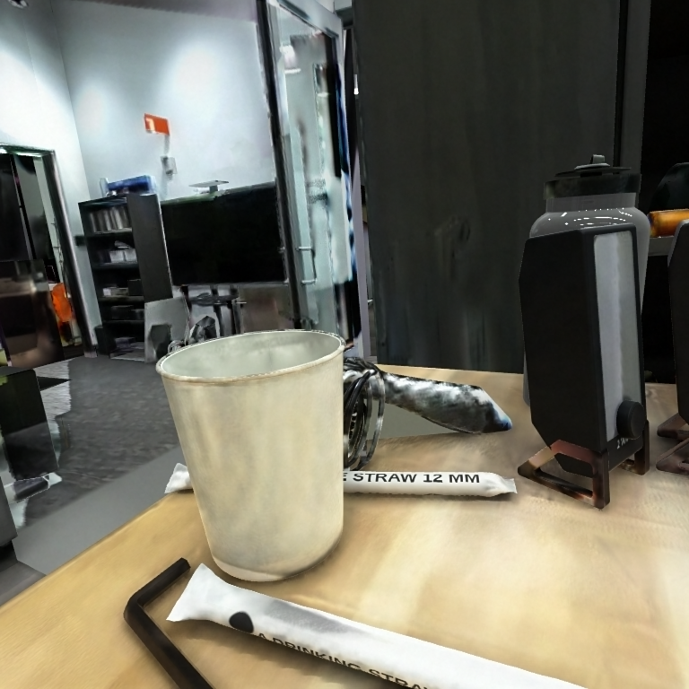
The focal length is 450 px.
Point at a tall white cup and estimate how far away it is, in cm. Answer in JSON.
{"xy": [279, 437], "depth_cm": 21.3}
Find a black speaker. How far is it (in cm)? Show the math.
Pixel: (590, 370)
Opposite edges: (579, 228), (584, 502)
Size in pixels = √((584 - 579)² + (502 - 228)²) = 274 px
Actual size ≈ 16.8 cm
Distance = focal length · actual size / size in pixels = 450 · 16.8 / 274 = 27.6 cm
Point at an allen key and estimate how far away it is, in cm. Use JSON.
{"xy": [150, 593], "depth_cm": 22.9}
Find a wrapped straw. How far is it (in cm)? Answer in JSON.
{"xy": [407, 486], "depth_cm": 30.1}
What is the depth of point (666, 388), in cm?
45.1
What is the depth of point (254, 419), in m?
0.207
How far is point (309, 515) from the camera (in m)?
0.234
